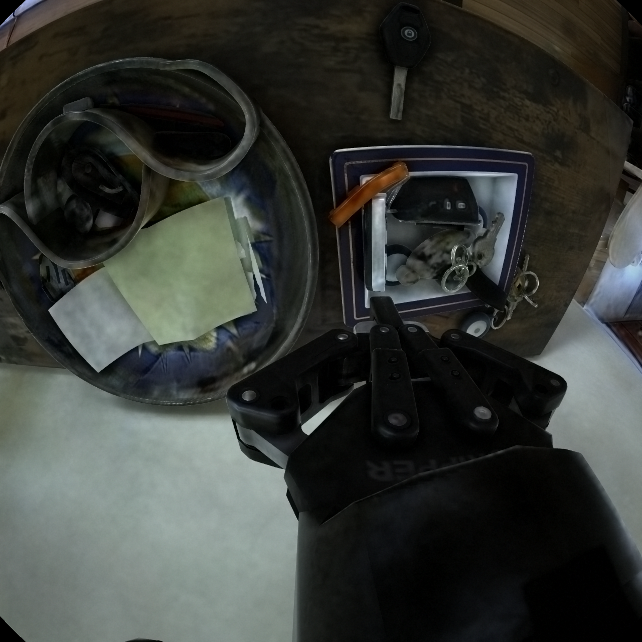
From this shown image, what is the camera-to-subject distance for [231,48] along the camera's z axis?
0.130 meters

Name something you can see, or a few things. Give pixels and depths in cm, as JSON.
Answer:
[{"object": "pale yellow paper note", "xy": [206, 283], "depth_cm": 21.5}]

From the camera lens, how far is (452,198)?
19.0 centimetres

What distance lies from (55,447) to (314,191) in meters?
0.359

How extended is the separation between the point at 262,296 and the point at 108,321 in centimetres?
14.7

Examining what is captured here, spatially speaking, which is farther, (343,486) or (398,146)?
(398,146)

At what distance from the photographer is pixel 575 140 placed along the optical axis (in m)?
0.175

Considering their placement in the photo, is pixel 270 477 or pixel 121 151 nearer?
pixel 121 151

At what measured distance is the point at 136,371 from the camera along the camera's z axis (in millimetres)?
251

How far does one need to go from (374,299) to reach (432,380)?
7.3 centimetres

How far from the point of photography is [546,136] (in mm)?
177

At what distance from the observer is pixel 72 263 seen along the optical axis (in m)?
0.153

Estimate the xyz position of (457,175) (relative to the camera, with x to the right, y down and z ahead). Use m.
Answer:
(0.104, -0.111, 0.195)

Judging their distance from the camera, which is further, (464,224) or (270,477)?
(270,477)

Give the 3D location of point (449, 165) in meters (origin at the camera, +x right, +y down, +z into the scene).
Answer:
(0.088, -0.106, 0.173)

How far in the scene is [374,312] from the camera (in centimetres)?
15.1

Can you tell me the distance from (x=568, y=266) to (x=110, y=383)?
514mm

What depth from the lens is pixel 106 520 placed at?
17.2cm
